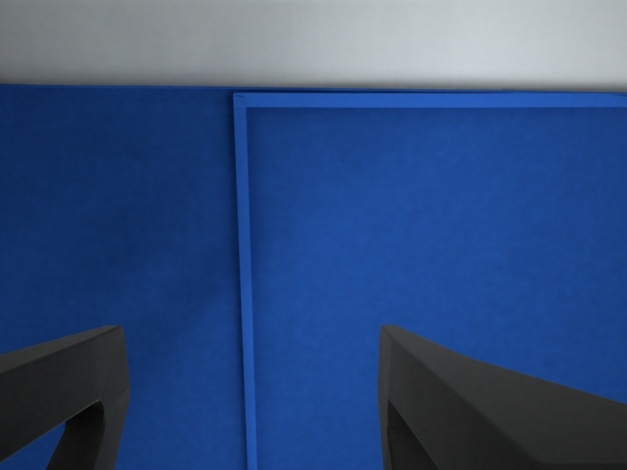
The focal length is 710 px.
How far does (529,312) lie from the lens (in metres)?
0.19

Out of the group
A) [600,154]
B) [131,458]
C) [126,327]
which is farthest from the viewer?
[131,458]

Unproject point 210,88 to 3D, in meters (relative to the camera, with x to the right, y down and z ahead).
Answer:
(-0.023, -0.033, 0.162)

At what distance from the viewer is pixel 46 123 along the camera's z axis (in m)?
0.17

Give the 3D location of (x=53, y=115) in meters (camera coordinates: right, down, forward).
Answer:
(-0.060, -0.027, 0.164)

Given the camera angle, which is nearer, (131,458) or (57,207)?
(57,207)

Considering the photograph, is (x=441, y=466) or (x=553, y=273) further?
(x=553, y=273)

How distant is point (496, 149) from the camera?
168 millimetres

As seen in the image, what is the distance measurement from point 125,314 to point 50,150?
0.05 meters

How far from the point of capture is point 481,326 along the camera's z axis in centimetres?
19.3

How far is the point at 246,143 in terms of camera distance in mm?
163

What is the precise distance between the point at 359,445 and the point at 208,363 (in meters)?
0.05

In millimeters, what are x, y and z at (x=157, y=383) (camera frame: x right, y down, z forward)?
(-44, 42, 202)

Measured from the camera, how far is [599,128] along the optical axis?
0.545ft

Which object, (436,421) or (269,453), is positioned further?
(269,453)

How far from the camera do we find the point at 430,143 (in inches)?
6.56

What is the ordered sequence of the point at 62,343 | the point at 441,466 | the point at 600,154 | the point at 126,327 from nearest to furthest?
the point at 441,466 → the point at 62,343 → the point at 600,154 → the point at 126,327

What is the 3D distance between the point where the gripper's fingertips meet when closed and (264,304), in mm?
63

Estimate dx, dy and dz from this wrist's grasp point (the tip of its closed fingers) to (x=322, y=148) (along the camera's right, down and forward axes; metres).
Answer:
(0.012, -0.042, 0.043)

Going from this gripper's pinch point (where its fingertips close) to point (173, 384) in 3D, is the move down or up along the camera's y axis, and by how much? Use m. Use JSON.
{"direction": "down", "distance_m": 0.021}

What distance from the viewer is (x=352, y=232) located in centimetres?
17.7

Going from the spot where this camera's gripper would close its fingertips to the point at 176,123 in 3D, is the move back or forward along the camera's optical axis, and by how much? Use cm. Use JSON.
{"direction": "forward", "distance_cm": 4.2}

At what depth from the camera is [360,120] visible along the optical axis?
163 mm

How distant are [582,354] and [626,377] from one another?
0.02 m

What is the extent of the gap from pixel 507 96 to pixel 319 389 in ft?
0.31

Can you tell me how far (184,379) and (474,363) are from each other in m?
0.13

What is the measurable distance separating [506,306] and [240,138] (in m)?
0.08
